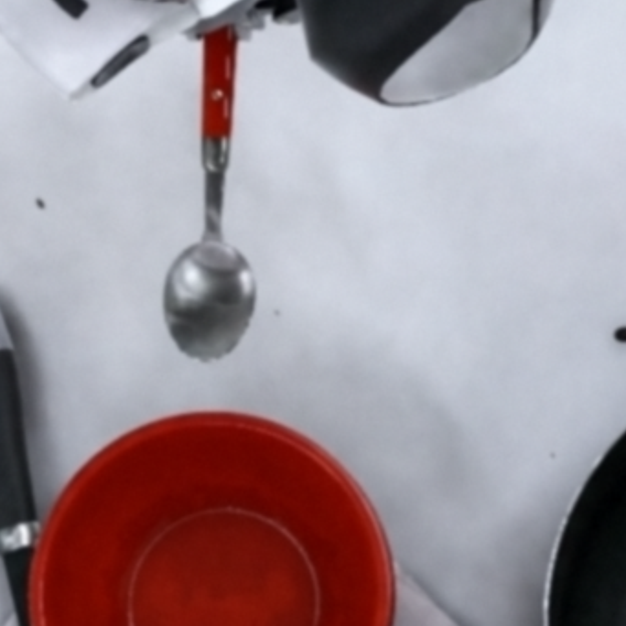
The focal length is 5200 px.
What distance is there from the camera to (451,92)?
2.066m

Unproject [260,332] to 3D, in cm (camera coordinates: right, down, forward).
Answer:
(-2.4, 0.9, 241.8)

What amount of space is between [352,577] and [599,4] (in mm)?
302

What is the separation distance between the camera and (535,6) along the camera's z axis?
203.5cm

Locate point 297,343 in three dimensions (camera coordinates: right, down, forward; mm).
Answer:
(-7, 14, 2415)

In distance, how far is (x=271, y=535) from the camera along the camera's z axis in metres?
2.371

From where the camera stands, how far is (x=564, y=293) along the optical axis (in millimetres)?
2410

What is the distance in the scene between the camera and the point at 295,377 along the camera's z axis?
241.2 centimetres

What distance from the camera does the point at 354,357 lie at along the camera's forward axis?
2.412 meters

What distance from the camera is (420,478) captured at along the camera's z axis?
2398 mm

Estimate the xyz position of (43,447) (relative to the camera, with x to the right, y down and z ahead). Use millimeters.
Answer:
(-126, 63, 2415)

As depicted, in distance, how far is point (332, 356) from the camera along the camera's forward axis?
2.413 metres

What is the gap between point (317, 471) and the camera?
233.0 cm
